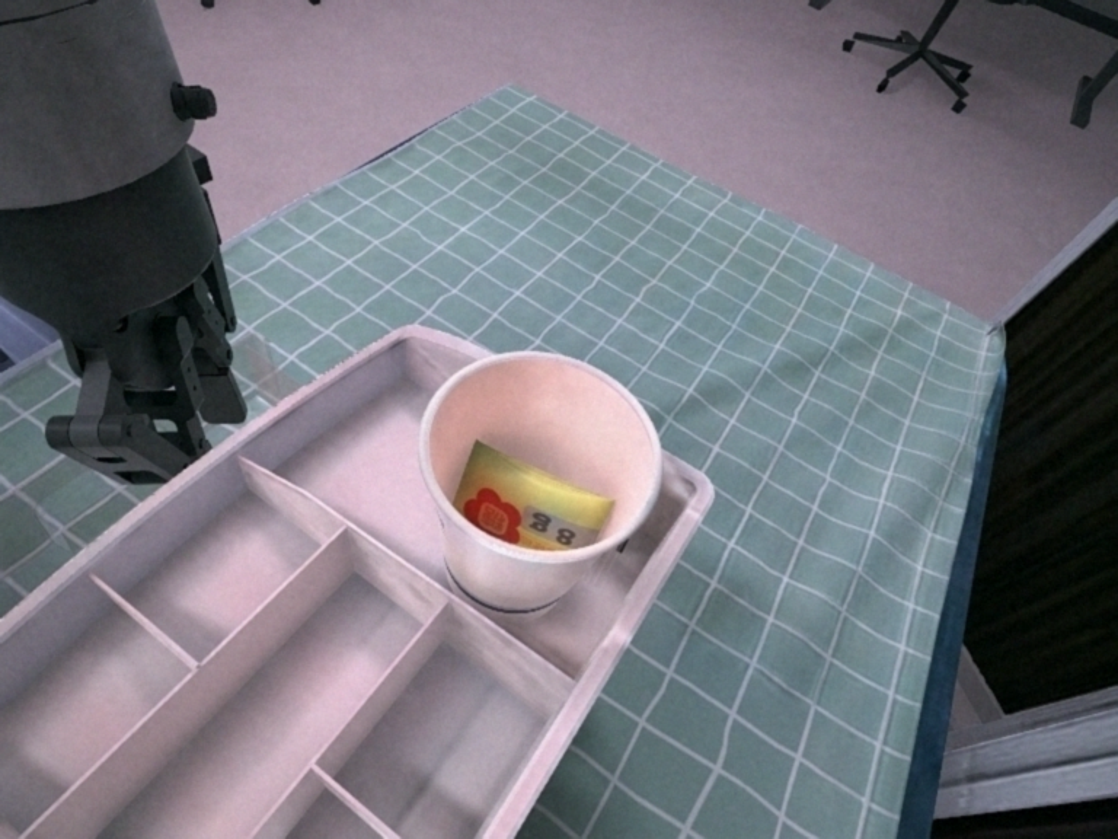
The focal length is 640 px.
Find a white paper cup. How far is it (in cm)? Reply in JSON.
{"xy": [520, 412], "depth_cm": 23.5}
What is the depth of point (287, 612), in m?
0.219
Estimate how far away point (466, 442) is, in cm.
23.2
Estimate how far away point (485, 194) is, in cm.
71.5
